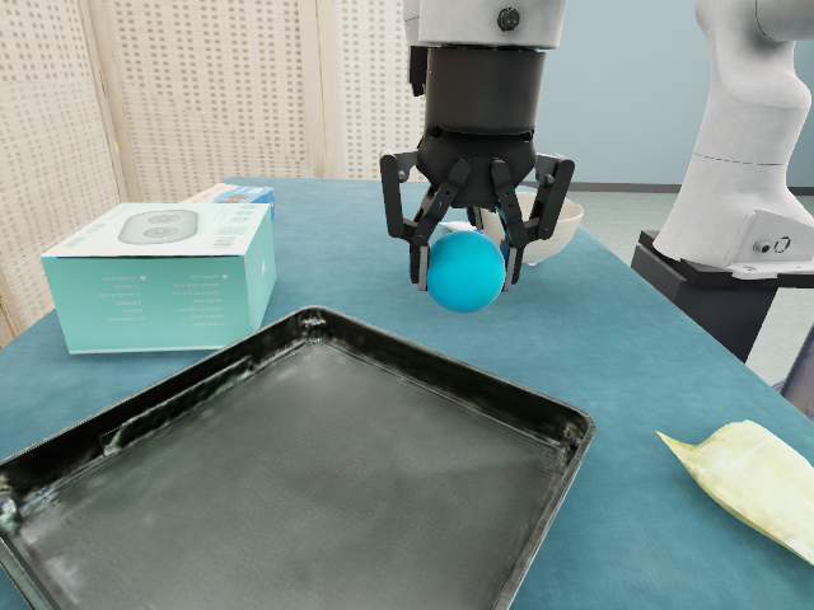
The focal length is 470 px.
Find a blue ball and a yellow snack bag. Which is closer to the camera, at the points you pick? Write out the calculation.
Blue ball: at (462, 257), depth ≈ 34.4 cm
Yellow snack bag: at (753, 469), depth ≈ 29.6 cm
Compare the depths: 29.6 < 34.4
Closer: yellow snack bag
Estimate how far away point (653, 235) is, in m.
0.76
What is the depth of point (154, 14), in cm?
102.8
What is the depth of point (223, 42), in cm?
106.3
